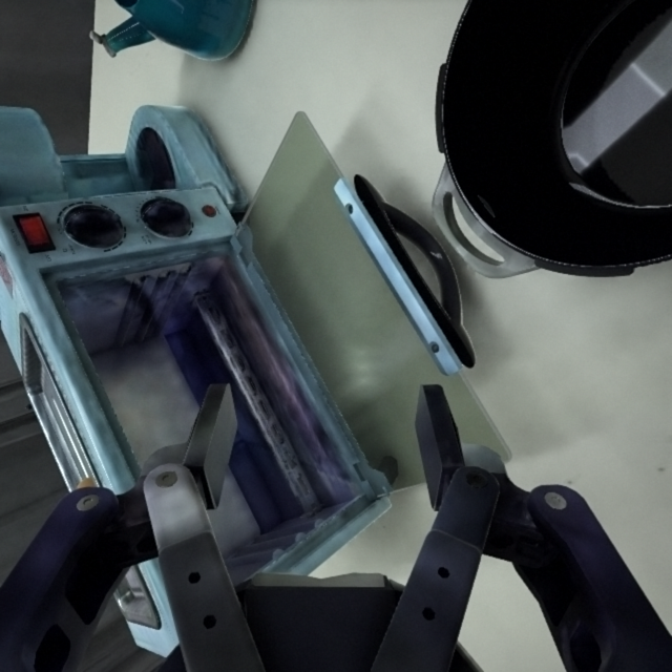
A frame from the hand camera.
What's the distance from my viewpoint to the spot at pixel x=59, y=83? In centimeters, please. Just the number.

81.9

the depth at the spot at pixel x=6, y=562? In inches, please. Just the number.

51.4

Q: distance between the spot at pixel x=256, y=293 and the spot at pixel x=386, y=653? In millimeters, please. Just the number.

334

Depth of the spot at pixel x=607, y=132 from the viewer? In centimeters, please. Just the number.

20.5

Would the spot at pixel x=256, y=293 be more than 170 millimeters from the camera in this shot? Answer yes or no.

Yes.

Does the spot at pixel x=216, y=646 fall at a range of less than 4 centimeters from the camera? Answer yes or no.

No.

